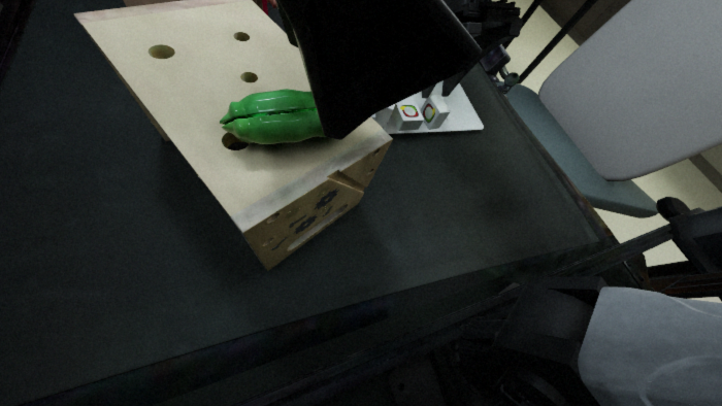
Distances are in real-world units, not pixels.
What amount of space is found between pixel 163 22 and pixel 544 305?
0.35 metres

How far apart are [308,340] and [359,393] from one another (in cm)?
6.4

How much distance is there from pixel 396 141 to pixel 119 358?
0.36 metres

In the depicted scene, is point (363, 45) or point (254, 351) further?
point (254, 351)

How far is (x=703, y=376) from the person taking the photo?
89 mm

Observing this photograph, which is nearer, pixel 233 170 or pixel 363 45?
pixel 363 45

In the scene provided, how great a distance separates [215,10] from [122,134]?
177 mm

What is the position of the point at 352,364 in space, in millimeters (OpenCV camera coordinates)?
(-6, 138, 213)

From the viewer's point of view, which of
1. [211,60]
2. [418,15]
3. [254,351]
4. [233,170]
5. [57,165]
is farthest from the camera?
[57,165]

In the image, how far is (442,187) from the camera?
344mm

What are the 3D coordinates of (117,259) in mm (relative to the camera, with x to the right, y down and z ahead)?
(-215, 49, 226)

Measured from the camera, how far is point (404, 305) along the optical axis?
262 mm

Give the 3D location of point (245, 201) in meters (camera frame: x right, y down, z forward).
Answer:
(-0.065, -0.001, 0.143)

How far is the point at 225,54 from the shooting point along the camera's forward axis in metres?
0.19

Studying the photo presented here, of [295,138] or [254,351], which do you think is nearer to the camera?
[295,138]

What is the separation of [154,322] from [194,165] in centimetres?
15.7

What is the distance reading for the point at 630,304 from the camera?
0.411 ft

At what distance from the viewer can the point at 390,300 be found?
26.2cm

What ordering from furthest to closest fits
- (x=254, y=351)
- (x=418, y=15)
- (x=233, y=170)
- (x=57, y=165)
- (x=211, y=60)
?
(x=57, y=165), (x=254, y=351), (x=211, y=60), (x=233, y=170), (x=418, y=15)

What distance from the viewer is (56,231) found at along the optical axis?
0.741 ft

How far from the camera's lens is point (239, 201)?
0.466 ft

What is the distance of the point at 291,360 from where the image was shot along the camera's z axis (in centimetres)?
22.2

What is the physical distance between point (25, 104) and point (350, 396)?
17.44 inches
